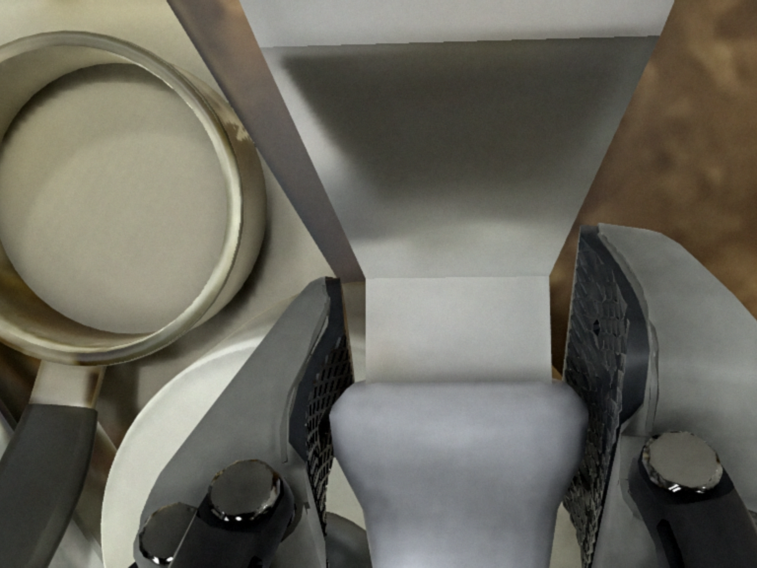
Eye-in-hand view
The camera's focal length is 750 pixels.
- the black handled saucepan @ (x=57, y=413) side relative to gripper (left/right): Left
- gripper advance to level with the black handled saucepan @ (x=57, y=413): 45mm
